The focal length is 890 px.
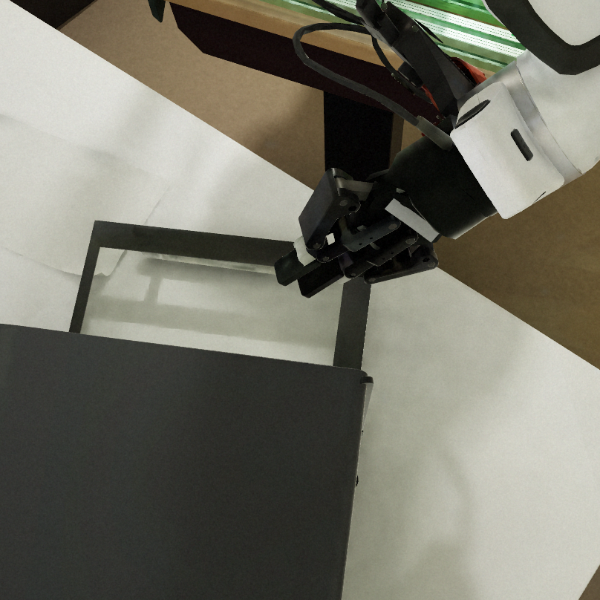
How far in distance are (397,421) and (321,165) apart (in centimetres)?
115.6

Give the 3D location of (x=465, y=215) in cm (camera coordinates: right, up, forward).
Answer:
(11.2, 5.7, 60.2)

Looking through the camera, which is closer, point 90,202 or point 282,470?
point 282,470

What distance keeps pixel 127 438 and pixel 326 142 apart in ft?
2.503

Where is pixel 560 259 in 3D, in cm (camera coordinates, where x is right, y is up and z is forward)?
(52.4, 8.1, 179.0)

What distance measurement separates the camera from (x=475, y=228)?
182.8cm

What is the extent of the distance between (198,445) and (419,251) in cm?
22.3

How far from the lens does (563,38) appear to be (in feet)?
1.685

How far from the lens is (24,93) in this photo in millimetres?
1031

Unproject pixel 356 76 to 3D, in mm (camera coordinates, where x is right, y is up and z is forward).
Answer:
(71, 283, 1129)

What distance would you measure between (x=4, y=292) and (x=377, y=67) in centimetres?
52.0

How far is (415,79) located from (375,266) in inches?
5.65

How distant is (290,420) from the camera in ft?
2.007

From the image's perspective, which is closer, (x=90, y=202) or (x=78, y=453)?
(x=78, y=453)

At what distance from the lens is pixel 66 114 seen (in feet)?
3.329

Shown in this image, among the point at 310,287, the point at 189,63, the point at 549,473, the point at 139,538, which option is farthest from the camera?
the point at 189,63

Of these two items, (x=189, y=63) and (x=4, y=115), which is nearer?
(x=4, y=115)

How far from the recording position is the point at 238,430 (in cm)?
60.9

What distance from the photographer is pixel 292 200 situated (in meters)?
0.953

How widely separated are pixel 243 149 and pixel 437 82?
406mm

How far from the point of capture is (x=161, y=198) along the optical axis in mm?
956

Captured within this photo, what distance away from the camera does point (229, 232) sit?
3.064 feet

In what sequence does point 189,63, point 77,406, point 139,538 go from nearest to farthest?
point 139,538 → point 77,406 → point 189,63
